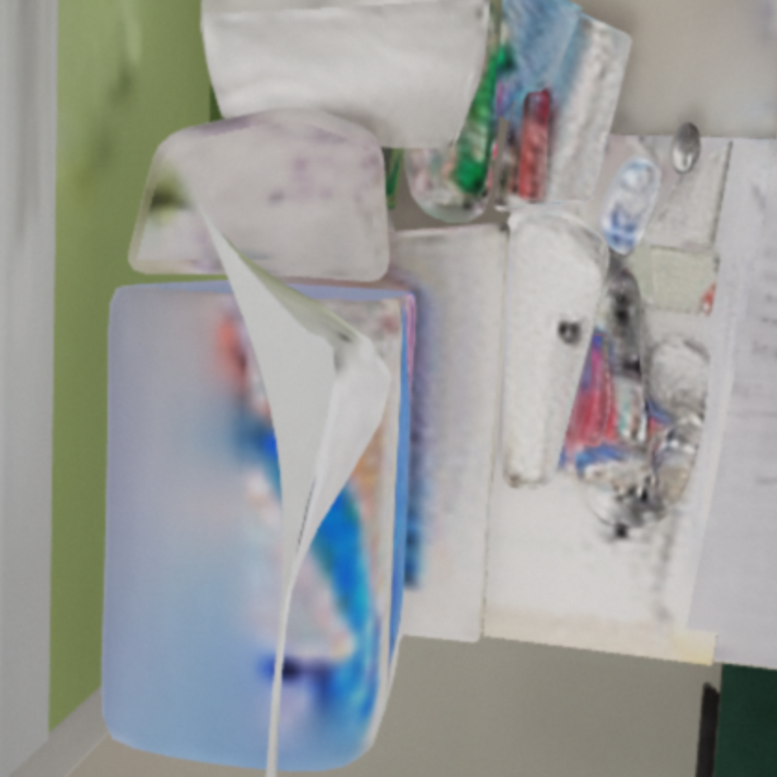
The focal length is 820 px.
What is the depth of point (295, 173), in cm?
25.5
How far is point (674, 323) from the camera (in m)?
0.353
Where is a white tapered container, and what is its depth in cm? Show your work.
Pixel: (564, 282)
Endpoints: (549, 482), (560, 209)
Apparent size = sqrt((560 - 549)**2 + (482 - 209)**2) = 273 px
True size ~ 11.6 cm
Depth = focal length * true size / apparent size = 820 * 11.6 / 273 = 34.8 cm
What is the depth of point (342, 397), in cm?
18.4
